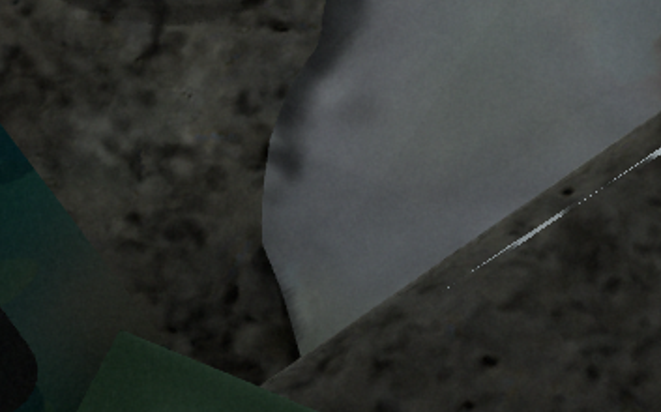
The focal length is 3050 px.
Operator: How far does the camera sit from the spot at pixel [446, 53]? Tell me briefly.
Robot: The camera is 69.9 cm from the spot at pixel [446, 53].
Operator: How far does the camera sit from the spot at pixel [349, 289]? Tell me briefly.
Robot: The camera is 67.5 cm from the spot at pixel [349, 289].
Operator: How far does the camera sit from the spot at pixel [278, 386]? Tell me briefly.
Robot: The camera is 55.8 cm from the spot at pixel [278, 386].
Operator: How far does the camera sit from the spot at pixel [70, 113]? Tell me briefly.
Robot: The camera is 70.9 cm from the spot at pixel [70, 113].
